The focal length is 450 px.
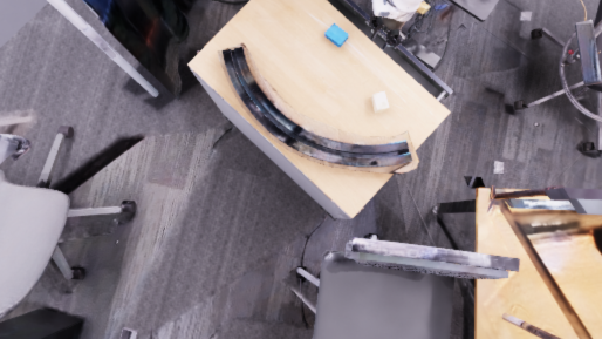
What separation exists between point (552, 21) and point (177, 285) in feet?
7.74

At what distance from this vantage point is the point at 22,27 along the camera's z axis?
2.34m

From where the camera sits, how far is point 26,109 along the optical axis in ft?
7.53

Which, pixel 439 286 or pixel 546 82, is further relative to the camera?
pixel 546 82

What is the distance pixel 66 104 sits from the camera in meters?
2.30

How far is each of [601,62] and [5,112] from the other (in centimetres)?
276.1

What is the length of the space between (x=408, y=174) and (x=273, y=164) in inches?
27.00

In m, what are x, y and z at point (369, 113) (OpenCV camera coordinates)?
(0.214, -0.176, 1.399)

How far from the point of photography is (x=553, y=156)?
89.58 inches

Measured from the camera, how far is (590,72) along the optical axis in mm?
1201

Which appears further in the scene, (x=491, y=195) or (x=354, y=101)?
(x=491, y=195)

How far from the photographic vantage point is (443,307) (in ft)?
5.67

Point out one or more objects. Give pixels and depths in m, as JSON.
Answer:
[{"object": "grey chair", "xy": [380, 312], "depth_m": 1.726}, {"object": "long curved strip", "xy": [369, 154], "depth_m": 1.315}]

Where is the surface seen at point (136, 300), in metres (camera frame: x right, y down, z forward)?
(-0.812, 0.647, 2.197)

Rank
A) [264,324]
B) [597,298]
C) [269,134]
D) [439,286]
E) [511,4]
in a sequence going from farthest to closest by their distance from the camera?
[511,4], [264,324], [439,286], [597,298], [269,134]

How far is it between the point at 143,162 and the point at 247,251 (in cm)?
69.5

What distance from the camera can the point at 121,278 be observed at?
86.91 inches

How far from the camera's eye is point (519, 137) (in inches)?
89.96
